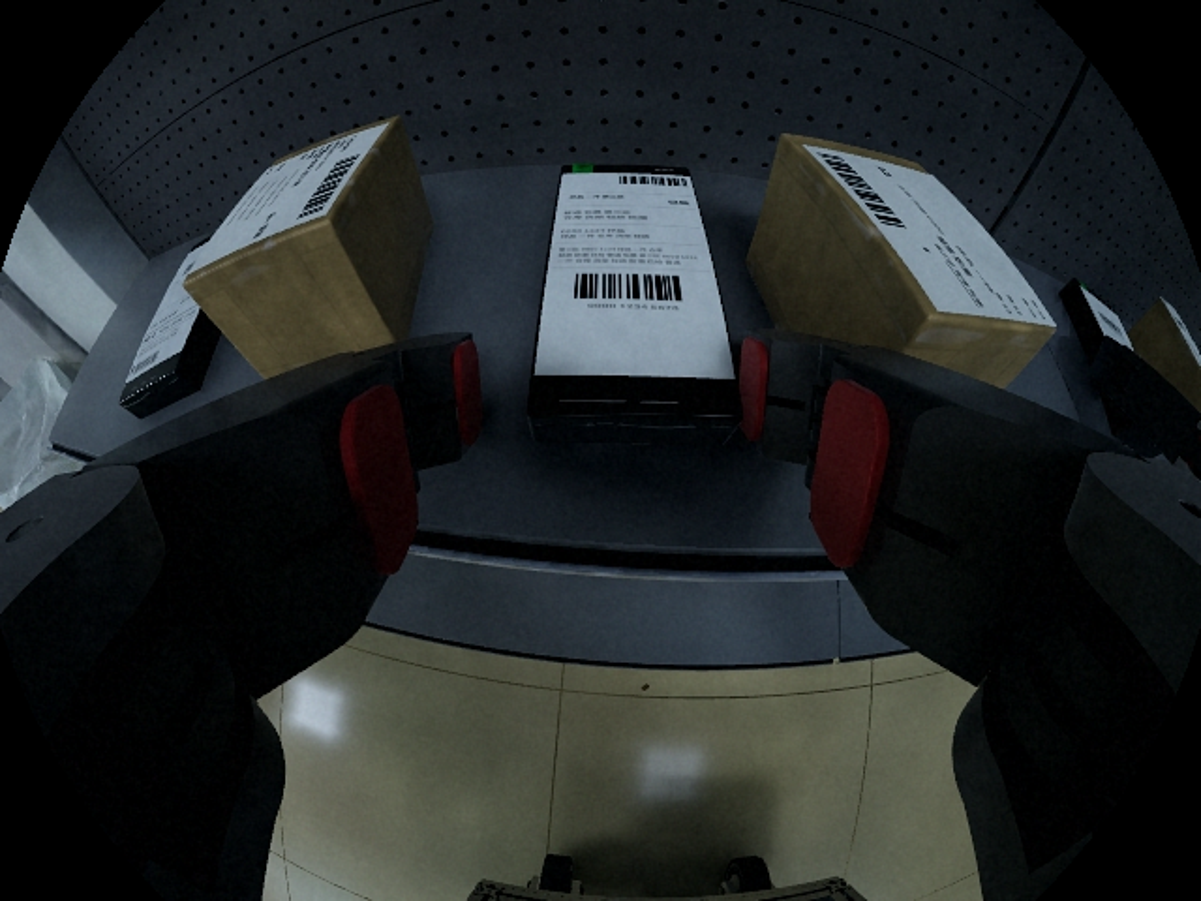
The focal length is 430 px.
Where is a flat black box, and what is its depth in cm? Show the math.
Location: (665, 314)
Opposite edges: (540, 302), (724, 306)
Apparent span = √((724 − 540)² + (306 − 302)²) = 184 px
Real span ≈ 7.6 cm
Depth = focal length × real span ÷ apparent span = 430 × 7.6 ÷ 184 = 17.8 cm
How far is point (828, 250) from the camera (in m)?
0.138
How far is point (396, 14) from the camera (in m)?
0.158
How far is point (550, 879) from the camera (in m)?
0.429
